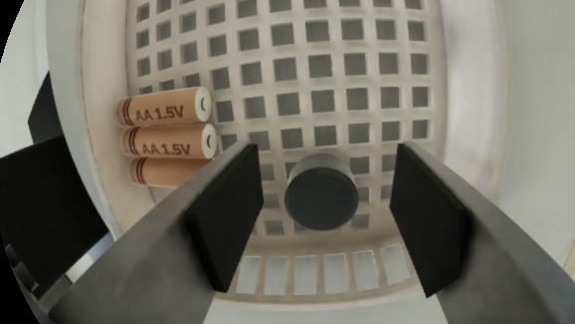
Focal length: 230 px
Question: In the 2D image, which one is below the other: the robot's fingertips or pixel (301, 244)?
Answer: pixel (301, 244)

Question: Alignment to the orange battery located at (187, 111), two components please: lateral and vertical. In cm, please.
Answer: left 5.2cm, then up 2.2cm

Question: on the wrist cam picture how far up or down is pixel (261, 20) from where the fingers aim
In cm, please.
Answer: up 5.6cm

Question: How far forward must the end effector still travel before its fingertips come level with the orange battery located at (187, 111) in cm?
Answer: approx. 0.6cm

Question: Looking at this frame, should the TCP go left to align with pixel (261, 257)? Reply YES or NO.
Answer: YES

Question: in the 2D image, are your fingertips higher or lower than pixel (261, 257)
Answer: higher

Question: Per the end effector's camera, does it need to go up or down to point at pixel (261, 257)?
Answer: down

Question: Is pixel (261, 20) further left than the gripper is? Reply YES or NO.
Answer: YES

